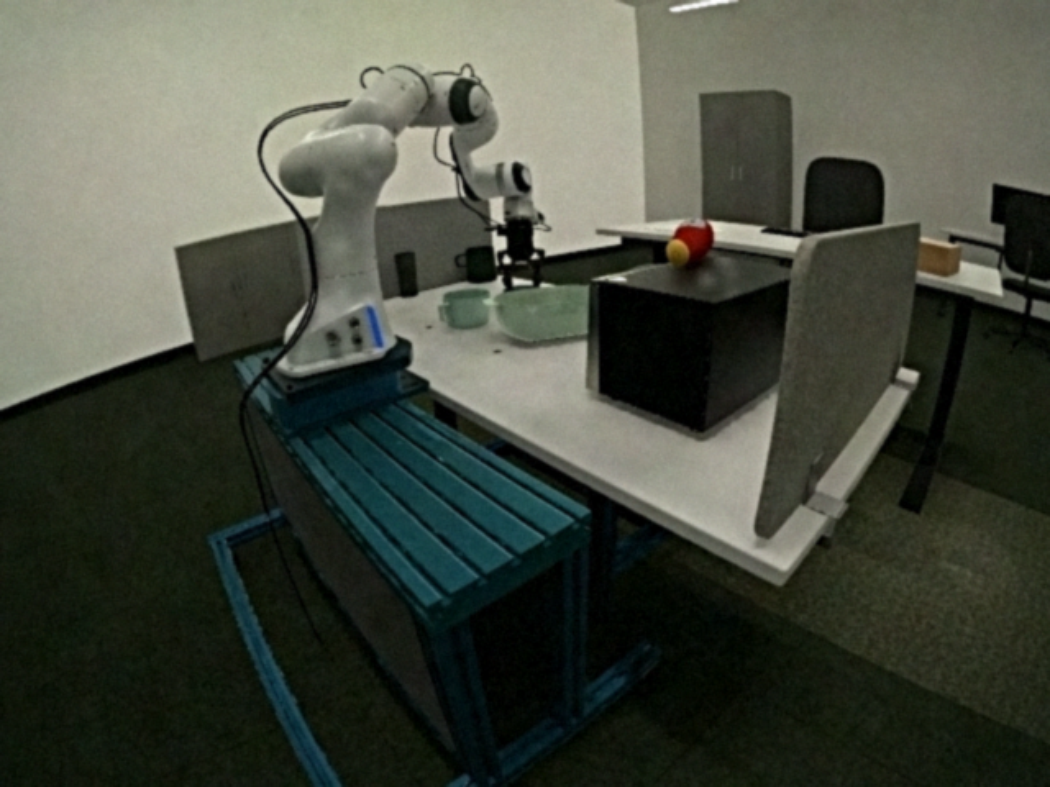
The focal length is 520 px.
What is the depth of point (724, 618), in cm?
107.6
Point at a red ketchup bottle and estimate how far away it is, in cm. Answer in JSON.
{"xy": [684, 248], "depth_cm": 81.9}
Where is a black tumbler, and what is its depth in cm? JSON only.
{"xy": [409, 282], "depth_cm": 169.0}
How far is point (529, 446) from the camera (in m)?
0.759
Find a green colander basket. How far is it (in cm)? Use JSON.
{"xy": [543, 315], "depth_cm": 110.6}
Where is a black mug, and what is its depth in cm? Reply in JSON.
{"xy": [478, 259], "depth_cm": 180.5}
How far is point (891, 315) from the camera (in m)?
0.697
